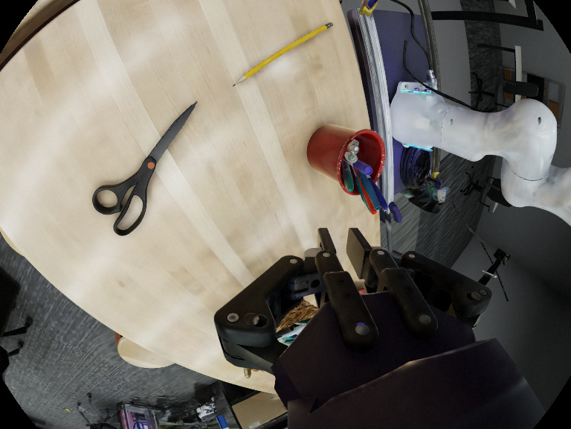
The lateral shift required before the jaws line up with the spot at (270,250) is 6.5 centimetres to the left.
With respect to the fingers, the spot at (161,207) is located on the left.
For the jaws to reach the black handled scissors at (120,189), they need to travel 22.9 centimetres to the left, 2.9 centimetres up and 5.7 centimetres forward.
In gripper coordinates, the vertical delta from the gripper's pointing axis to the yellow pencil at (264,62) is 16.6 centimetres up.
The separation between the fingertips and the spot at (132,156) measures 23.5 centimetres.
